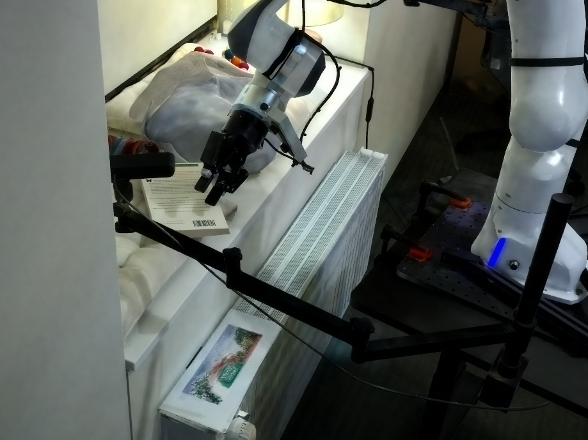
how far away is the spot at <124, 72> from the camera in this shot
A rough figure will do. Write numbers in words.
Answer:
One hundred eighty-three centimetres.
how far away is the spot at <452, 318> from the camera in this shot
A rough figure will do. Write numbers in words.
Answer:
One hundred thirty-six centimetres.
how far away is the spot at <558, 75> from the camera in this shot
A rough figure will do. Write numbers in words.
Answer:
One hundred nineteen centimetres.
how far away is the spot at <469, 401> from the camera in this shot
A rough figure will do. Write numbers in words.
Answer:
Two hundred seven centimetres.
